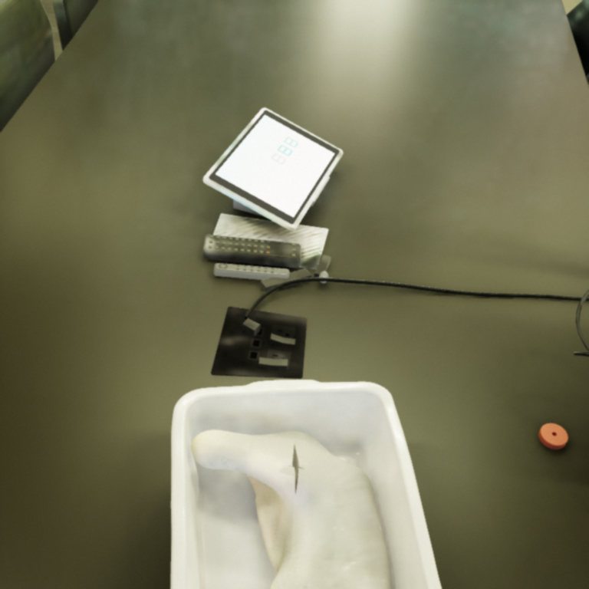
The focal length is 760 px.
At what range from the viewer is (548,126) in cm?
163.0

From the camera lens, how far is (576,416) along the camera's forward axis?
41.74 inches

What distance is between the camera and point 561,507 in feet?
3.12

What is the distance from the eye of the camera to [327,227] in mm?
1325

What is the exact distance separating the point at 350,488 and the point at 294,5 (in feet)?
4.83

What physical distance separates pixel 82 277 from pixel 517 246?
737 mm

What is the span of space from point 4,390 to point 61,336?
116 mm

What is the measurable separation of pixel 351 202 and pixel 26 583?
835 millimetres

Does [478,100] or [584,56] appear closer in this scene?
[478,100]

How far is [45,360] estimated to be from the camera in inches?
41.91

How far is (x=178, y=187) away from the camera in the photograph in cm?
137.7

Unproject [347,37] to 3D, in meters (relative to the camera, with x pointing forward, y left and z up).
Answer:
(1.869, -0.132, 0.633)

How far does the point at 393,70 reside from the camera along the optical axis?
1.76 meters

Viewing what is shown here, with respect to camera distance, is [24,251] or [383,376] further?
[24,251]

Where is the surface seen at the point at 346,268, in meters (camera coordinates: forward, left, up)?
(1.251, -0.085, 0.044)

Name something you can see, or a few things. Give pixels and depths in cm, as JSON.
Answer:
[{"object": "black cable", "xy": [389, 284], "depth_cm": 120.9}, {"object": "grey remote control", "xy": [254, 274], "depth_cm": 120.2}, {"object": "tablet", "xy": [299, 162], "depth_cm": 136.1}, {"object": "orange disc", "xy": [551, 435], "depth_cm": 101.9}]

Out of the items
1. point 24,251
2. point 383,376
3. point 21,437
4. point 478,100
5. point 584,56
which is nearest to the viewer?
point 21,437

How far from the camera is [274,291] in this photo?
3.929 ft
